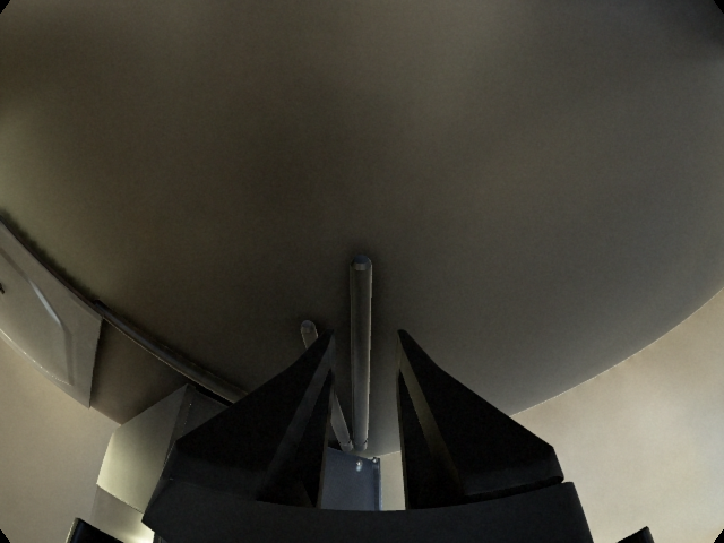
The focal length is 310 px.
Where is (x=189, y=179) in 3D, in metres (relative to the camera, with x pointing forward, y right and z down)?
(0.095, -0.062, -0.033)

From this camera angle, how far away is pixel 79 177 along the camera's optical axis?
0.294 feet

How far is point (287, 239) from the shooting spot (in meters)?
0.11

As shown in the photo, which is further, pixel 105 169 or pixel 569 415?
pixel 569 415

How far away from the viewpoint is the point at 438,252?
0.12 meters

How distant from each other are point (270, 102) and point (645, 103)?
0.14 meters

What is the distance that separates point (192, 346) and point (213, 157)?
12.1 cm

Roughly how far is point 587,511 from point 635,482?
46 millimetres

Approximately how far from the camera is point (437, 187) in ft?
0.32

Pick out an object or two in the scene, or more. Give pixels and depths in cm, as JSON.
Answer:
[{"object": "grey case side panel", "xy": [70, 339], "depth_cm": 15.6}, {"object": "thin dark rod", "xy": [363, 282], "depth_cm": 11.5}]

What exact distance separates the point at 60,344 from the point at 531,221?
1.091 feet

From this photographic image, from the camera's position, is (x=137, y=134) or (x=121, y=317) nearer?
(x=137, y=134)

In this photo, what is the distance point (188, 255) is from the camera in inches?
4.61

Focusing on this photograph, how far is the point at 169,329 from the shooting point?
0.15m

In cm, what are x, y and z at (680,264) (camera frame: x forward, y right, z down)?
(11.4, 19.4, -0.4)

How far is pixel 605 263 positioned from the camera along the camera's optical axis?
0.380ft

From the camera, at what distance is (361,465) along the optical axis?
0.819 ft

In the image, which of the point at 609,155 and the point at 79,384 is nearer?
the point at 609,155
